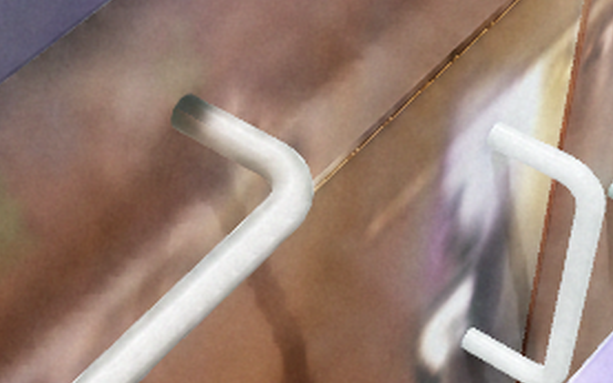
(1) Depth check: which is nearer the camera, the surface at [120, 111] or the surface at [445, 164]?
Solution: the surface at [120, 111]
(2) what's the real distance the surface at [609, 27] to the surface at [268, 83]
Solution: 7.5 in
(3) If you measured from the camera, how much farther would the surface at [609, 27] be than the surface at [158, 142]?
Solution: 7.2 in
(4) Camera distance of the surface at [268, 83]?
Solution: 12.0 in
